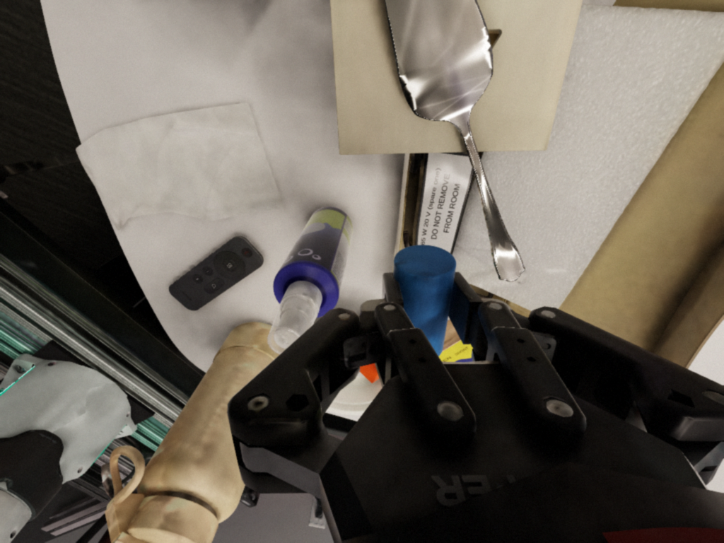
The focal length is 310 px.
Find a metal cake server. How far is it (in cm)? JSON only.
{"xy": [448, 92], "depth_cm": 17.4}
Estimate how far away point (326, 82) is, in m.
0.29
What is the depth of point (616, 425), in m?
0.08
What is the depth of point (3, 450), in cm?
33.8
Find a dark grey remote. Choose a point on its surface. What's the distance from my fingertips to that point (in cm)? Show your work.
Where the fingertips would meet: pixel (419, 288), depth ≈ 17.2 cm
Dark grey remote: pixel (217, 264), depth ≈ 38.3 cm
Ahead = object depth − fingertip depth = 38.3 − 17.2 = 21.1 cm
Right of the fingertips ≈ -20.8 cm
Down from the fingertips ≈ -1.7 cm
Straight-line distance = √(ahead² + right² + down²) = √(21.1² + (-20.8)² + (-1.7)²) = 29.7 cm
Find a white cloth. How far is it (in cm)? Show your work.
Location: (189, 157)
Edges: (168, 113), (186, 214)
Apparent span = √((186 − 168)² + (214 − 113)²) = 103 px
True span ≈ 10.4 cm
Depth = focal length × true span / apparent span = 310 × 10.4 / 103 = 31.3 cm
